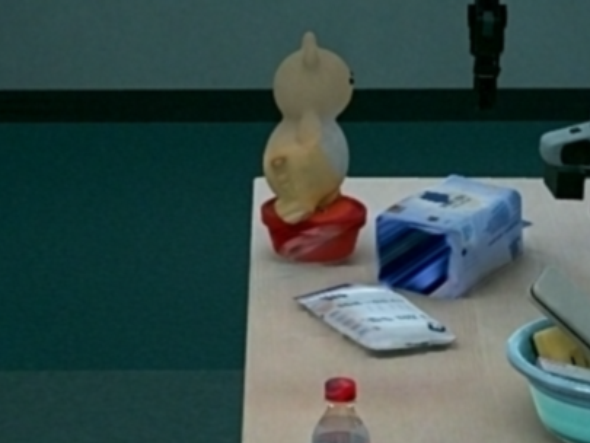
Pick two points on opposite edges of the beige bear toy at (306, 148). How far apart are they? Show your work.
Real size ≈ 21.1 cm
Edge pixels: (301, 221), (314, 35)
Size in pixels = √((314 − 301)² + (221 − 35)²) = 186 px
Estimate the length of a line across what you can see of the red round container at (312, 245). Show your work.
Real size ≈ 10.9 cm
Edge pixels: (268, 230), (364, 226)
Size in pixels = √((364 − 268)² + (230 − 226)²) = 96 px
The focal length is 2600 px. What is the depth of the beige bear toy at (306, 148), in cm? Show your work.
Depth = focal length × real size ÷ size in pixels = 2600 × 21.1 ÷ 186 = 294.9 cm
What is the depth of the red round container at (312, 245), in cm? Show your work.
Depth = focal length × real size ÷ size in pixels = 2600 × 10.9 ÷ 96 = 295.2 cm
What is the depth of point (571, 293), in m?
2.497
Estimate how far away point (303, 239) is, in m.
2.908
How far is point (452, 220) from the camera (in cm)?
281.9
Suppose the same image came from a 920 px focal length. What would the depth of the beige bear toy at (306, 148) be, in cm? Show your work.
Depth = focal length × real size ÷ size in pixels = 920 × 21.1 ÷ 186 = 104.4 cm
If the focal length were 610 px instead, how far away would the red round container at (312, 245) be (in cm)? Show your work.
Depth = focal length × real size ÷ size in pixels = 610 × 10.9 ÷ 96 = 69.3 cm
